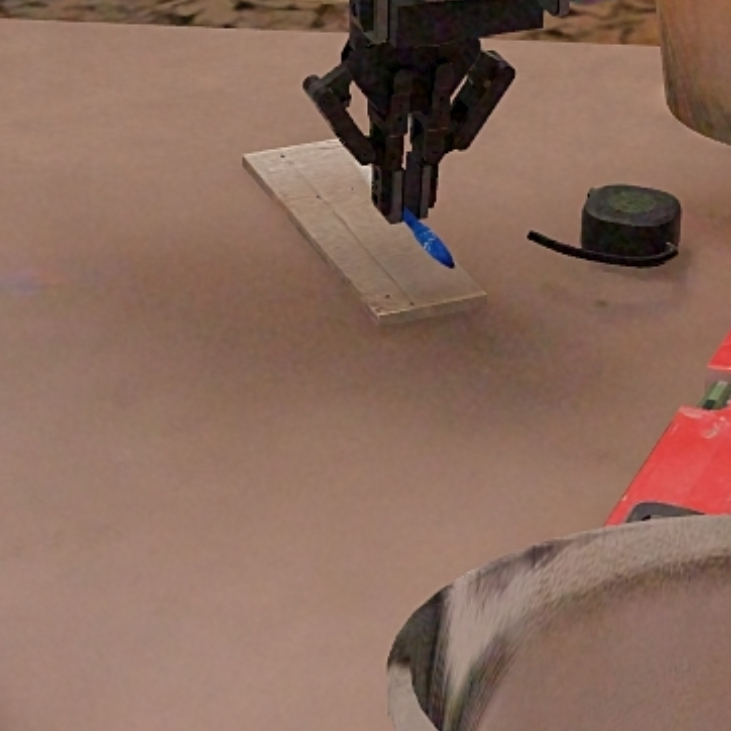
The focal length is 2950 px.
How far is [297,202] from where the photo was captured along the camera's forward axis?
188.9cm

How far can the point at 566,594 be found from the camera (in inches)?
48.80

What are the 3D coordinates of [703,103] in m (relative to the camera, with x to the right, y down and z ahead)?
(0.227, -0.176, 1.986)

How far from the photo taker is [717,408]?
65.18 inches

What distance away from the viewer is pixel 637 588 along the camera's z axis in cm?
125.3

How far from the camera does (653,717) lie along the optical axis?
4.155 ft

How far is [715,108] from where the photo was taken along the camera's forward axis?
1979 mm

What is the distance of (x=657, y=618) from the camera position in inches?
49.56

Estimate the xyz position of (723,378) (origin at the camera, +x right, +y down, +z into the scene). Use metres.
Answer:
(0.204, 0.007, 1.679)

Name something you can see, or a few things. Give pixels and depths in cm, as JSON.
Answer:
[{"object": "black tape measure", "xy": [616, 239], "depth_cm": 182.7}]

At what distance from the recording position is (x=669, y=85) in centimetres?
201.9
